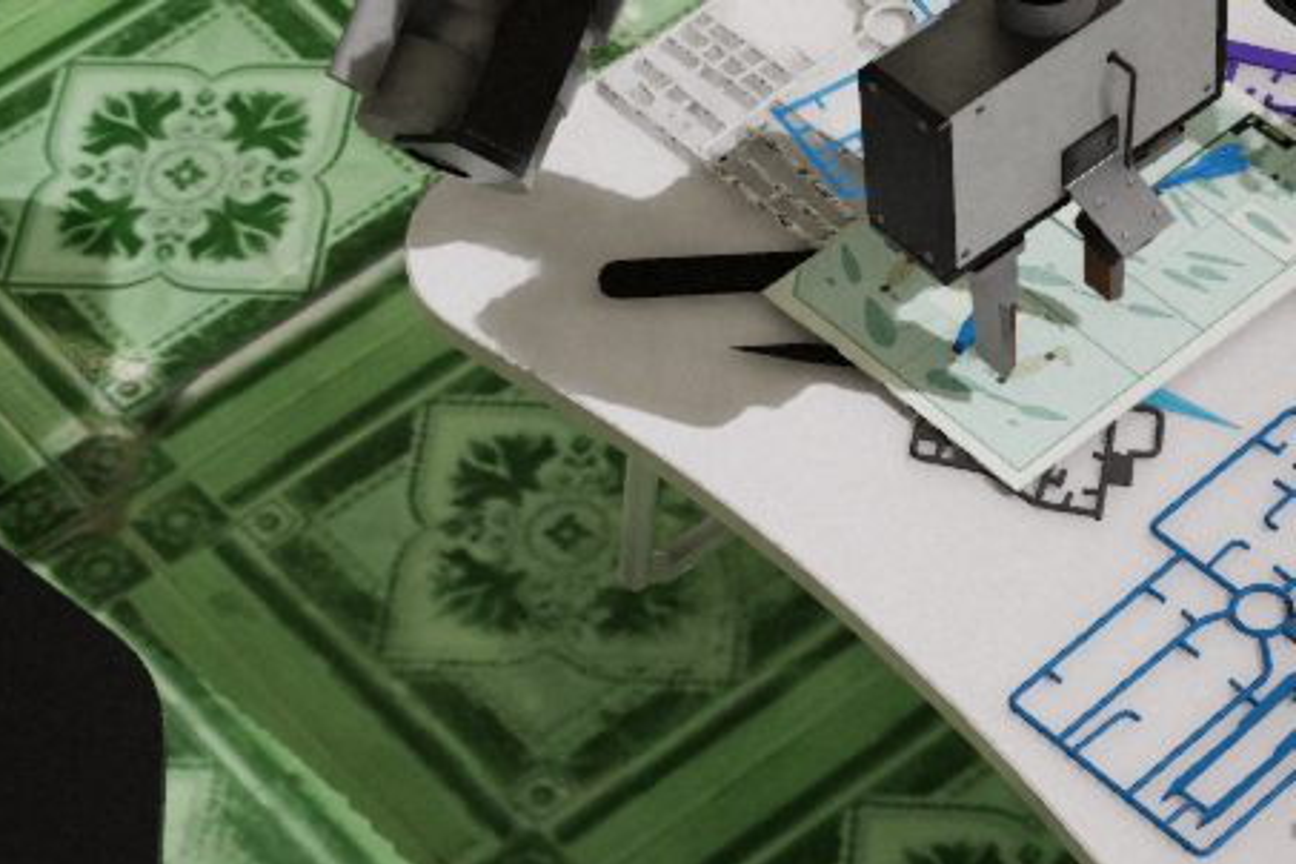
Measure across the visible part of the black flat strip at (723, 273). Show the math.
Physical size ~ 7.9 cm
Opposite edges: (598, 280), (792, 270)
Size in pixels = sqrt((792 - 598)**2 + (280 - 270)**2) = 194 px
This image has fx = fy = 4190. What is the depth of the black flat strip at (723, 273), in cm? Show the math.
Depth = focal length * physical size / size in pixels = 4190 * 7.9 / 194 = 170.6 cm
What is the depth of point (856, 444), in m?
1.650
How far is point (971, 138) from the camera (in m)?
1.487
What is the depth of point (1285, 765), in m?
1.534
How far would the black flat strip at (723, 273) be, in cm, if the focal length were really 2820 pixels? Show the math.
Depth = focal length * physical size / size in pixels = 2820 * 7.9 / 194 = 114.8 cm
